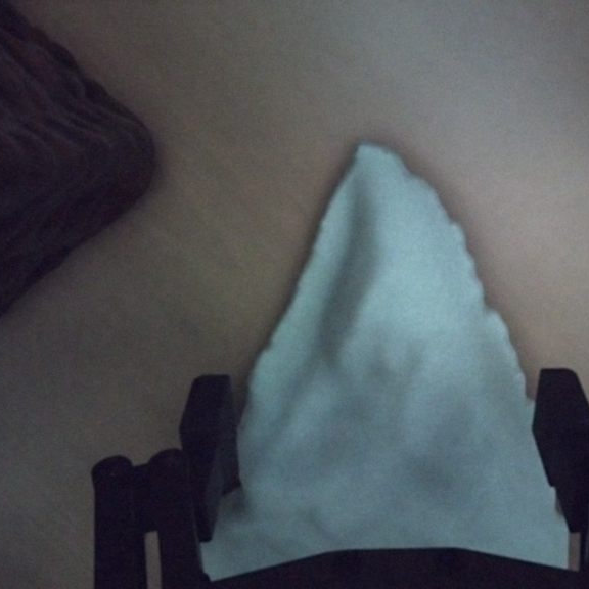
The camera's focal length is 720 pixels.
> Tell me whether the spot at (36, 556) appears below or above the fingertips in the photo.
The spot at (36, 556) appears below the fingertips in the photo.
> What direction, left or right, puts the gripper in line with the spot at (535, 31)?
My answer: right.
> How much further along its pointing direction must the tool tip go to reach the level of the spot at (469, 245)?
That'd be 5.2 centimeters.
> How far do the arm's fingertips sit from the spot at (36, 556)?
Roughly 12.7 centimeters.
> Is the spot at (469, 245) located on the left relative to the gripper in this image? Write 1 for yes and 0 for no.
0
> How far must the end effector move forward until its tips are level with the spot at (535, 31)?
7.2 centimeters from the fingertips.
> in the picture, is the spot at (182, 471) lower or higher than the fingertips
The spot at (182, 471) is lower in the picture.
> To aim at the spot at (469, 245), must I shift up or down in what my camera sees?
It's up.
